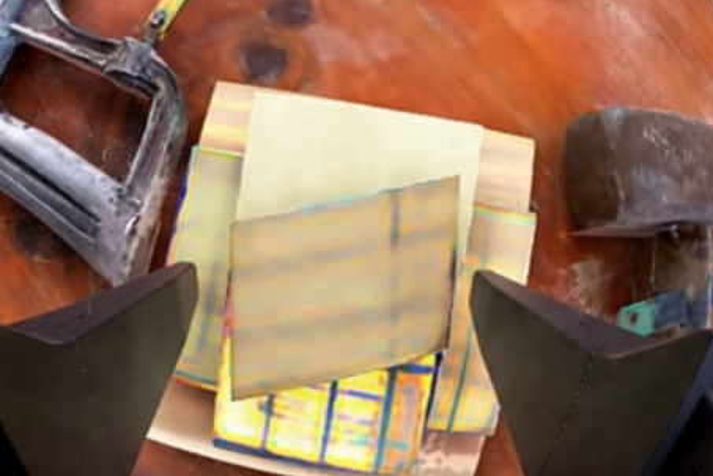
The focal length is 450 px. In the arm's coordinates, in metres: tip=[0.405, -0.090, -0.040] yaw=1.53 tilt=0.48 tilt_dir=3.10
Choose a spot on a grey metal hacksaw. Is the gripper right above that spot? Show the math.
Grey metal hacksaw: pixel (85, 205)
Going straight down, the gripper lands at: (334, 288)
Gap right in the picture ~ -0.090 m
Gap up in the picture ~ 0.022 m
Picture right, in the arm's axes = (cos(yaw), sin(yaw)) = (cos(1.53), sin(1.53)) = (0.041, 0.999)
Picture up, in the arm's axes = (-sin(yaw), cos(yaw)) = (-0.999, 0.041)
Move = gap right * picture right + gap up * picture up = -0.090 * (0.041, 0.999) + 0.022 * (-0.999, 0.041) = (-0.026, -0.089) m
Goal = tip + move = (0.405, -0.090) + (-0.026, -0.089) = (0.379, -0.179) m
Distance to move = sqrt((-0.026)**2 + (-0.089)**2) = 0.093 m
Lined up (within 0.02 m)? 0.093 >= 0.02, so no
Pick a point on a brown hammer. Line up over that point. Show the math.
Brown hammer: pixel (655, 167)
Going straight down, the gripper lands at: (334, 288)
Gap right in the picture ~ 0.114 m
Gap up in the picture ~ 0.038 m
Picture right, in the arm's axes = (cos(yaw), sin(yaw)) = (cos(1.53), sin(1.53)) = (0.041, 0.999)
Picture up, in the arm's axes = (-sin(yaw), cos(yaw)) = (-0.999, 0.041)
Move = gap right * picture right + gap up * picture up = 0.114 * (0.041, 0.999) + 0.038 * (-0.999, 0.041) = (-0.033, 0.115) m
Goal = tip + move = (0.405, -0.090) + (-0.033, 0.115) = (0.372, 0.025) m
Distance to move = sqrt((-0.033)**2 + 0.115**2) = 0.120 m
Already lined up (within 0.02 m)? 0.120 >= 0.02, so no
